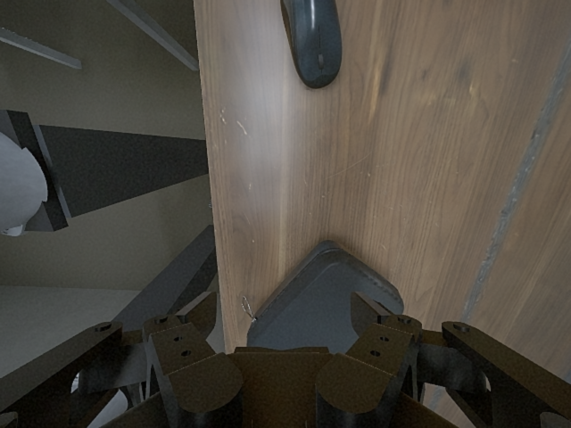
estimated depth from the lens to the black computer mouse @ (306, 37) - 8.4 inches
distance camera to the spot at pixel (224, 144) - 11.1 inches
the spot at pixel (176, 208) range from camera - 48.2 inches
